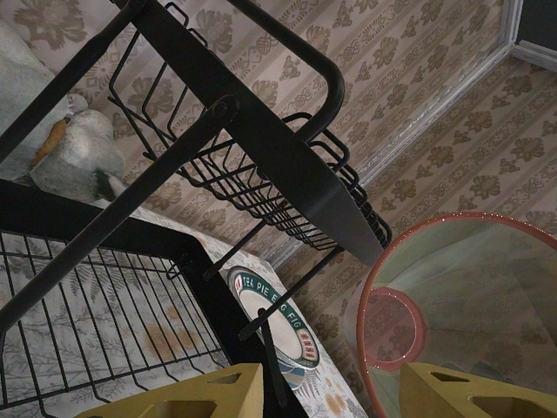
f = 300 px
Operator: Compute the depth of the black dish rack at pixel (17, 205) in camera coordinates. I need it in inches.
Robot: It's roughly 10.6 inches from the lens.
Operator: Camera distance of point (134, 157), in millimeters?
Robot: Looks like 534 millimeters.
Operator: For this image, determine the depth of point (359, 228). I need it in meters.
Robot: I'd estimate 0.146 meters.
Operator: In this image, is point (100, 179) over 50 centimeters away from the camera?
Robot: No
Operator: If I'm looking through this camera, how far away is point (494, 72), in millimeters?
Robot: Roughly 820 millimeters.
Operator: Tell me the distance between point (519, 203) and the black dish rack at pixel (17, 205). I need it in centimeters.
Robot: Around 88.7 centimeters, point to point.
